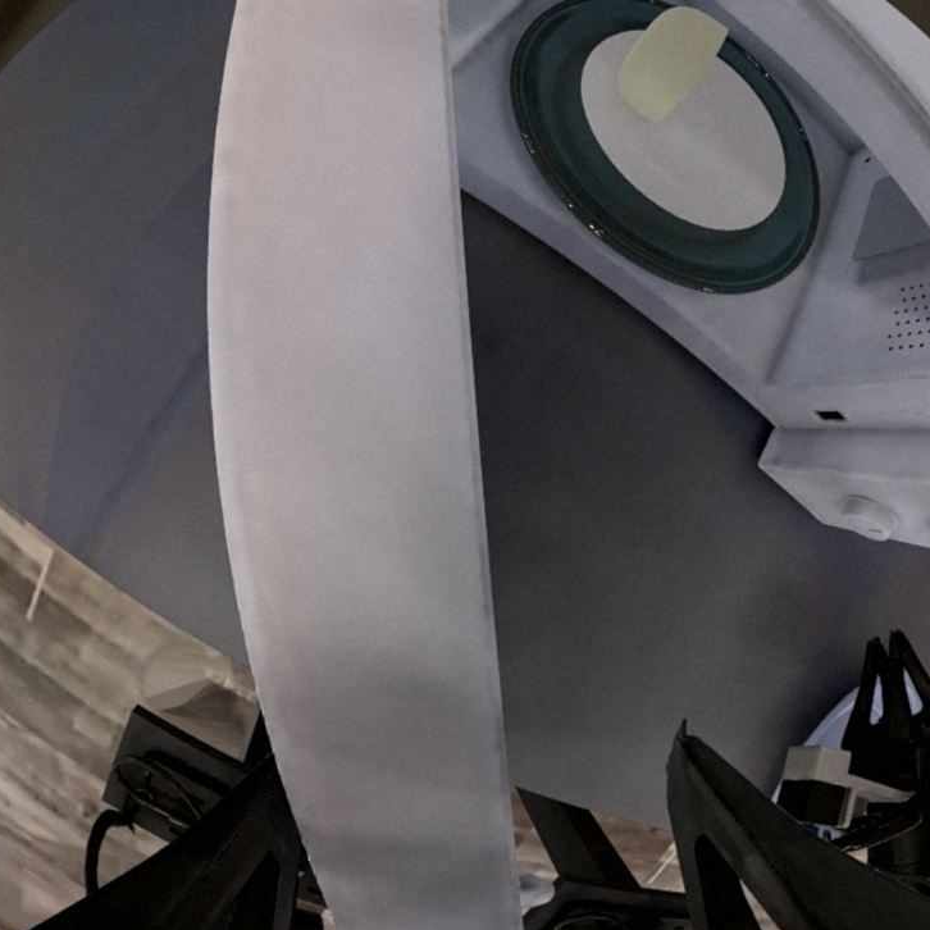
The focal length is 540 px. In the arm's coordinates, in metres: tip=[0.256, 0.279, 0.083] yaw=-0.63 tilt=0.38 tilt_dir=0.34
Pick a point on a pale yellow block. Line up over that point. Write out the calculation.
Pale yellow block: pixel (678, 49)
Spot straight below the gripper: (465, 726)
Error right in the picture ≈ 0.133 m
Error up in the picture ≈ 0.275 m
Picture right, in the arm's axes = (cos(yaw), sin(yaw)) = (cos(-0.63), sin(-0.63)) = (0.808, -0.589)
Picture up, in the arm's axes = (-sin(yaw), cos(yaw)) = (0.589, 0.808)
Move = error right · picture right + error up · picture up = 0.133 · (0.808, -0.589) + 0.275 · (0.589, 0.808) = (0.269, 0.144) m
Target = tip + move = (0.256, 0.279) + (0.269, 0.144) = (0.525, 0.423) m
Length of the move = √(0.269² + 0.144²) = 0.305 m
Already lined up (within 0.02 m)? 0.305 ≥ 0.02, so no
